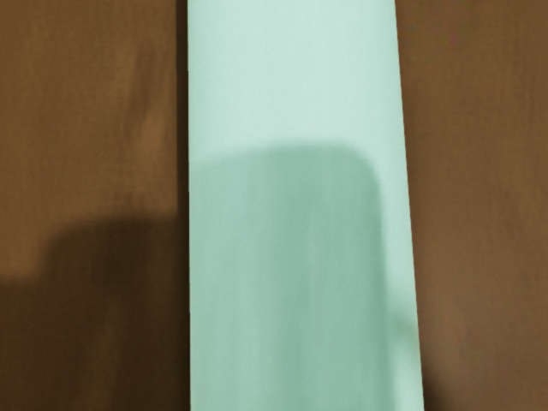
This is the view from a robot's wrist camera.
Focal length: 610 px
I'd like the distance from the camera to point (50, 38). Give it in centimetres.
Approximately 12.0 cm.
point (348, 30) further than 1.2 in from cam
yes
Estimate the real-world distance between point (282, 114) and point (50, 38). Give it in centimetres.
approx 6.7 cm
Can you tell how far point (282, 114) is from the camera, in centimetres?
Its depth is about 7.5 cm.
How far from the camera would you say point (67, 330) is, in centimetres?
Roughly 10.7 cm from the viewpoint.
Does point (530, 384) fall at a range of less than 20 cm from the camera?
yes
